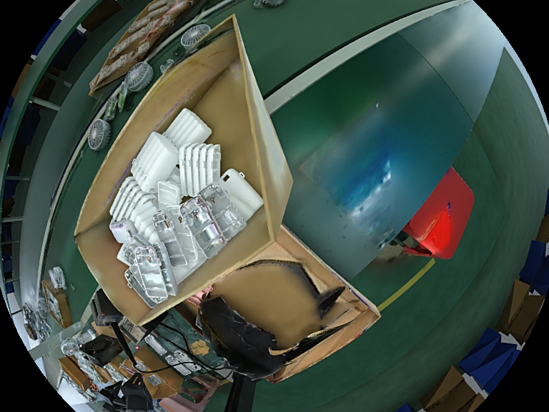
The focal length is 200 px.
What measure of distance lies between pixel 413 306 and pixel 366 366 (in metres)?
0.655

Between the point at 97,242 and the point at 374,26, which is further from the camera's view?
the point at 374,26

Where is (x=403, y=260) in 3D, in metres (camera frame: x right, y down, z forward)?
(0.877, 0.367, 1.108)

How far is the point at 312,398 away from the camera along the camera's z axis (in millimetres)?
1183

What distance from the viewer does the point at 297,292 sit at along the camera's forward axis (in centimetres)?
39.6

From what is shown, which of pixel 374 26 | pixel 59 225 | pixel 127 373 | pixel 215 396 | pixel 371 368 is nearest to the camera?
pixel 374 26

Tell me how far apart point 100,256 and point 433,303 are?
196.2 centimetres

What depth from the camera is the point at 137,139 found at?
248mm

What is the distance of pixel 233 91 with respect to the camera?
32.5cm

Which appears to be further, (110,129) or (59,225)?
(59,225)

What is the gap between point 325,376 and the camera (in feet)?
3.828

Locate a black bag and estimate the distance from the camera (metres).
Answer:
(248,359), 0.305 metres

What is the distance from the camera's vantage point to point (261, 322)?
403 mm

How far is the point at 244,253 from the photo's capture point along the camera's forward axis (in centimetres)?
23.2

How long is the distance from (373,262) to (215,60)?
128.5 centimetres

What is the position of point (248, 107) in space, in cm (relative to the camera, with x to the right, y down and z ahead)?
(-3.0, -11.2, 20.5)

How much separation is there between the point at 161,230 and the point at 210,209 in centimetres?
8.4

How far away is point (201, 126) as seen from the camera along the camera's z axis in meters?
0.299
